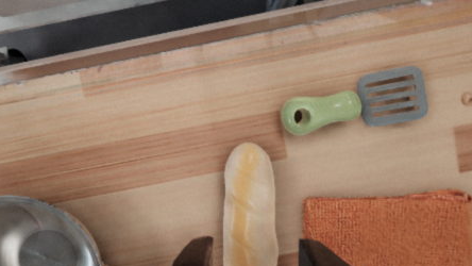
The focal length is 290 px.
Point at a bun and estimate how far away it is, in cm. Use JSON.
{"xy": [256, 184], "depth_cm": 15.3}
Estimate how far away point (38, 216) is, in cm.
17.5
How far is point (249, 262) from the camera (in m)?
0.15
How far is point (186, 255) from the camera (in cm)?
12.0
